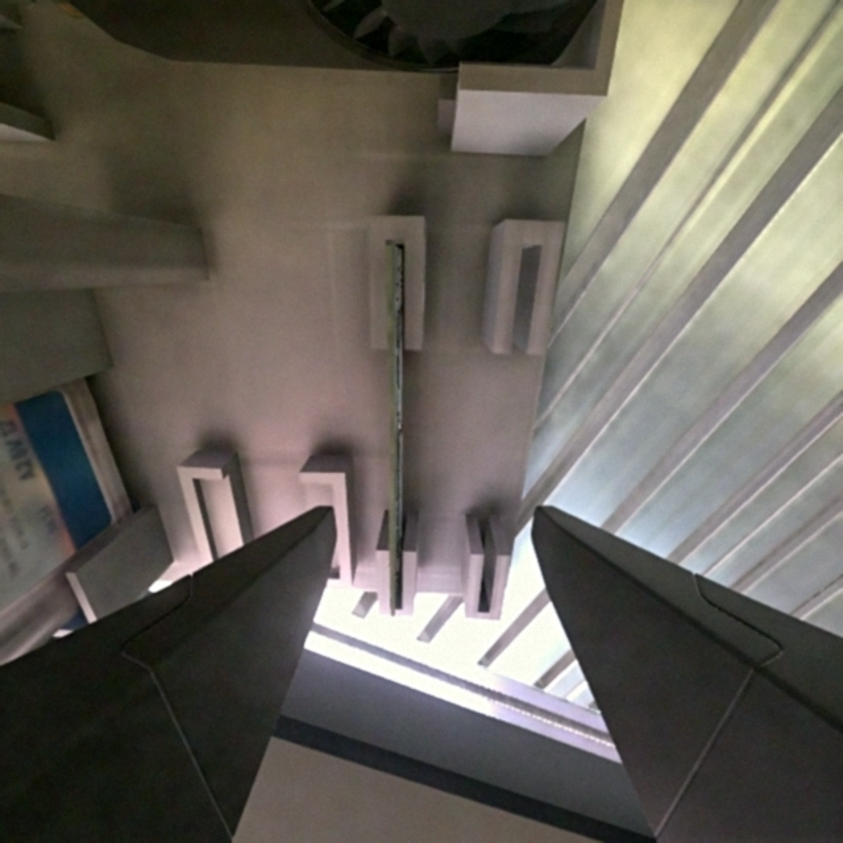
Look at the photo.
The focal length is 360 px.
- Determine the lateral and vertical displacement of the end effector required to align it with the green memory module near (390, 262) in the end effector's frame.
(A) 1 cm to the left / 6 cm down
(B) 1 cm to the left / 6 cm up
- B
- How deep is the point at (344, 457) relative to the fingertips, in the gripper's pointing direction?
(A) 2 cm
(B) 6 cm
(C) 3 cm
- B
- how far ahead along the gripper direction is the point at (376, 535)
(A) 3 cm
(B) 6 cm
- B
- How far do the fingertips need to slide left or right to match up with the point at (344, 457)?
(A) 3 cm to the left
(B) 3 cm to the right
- A
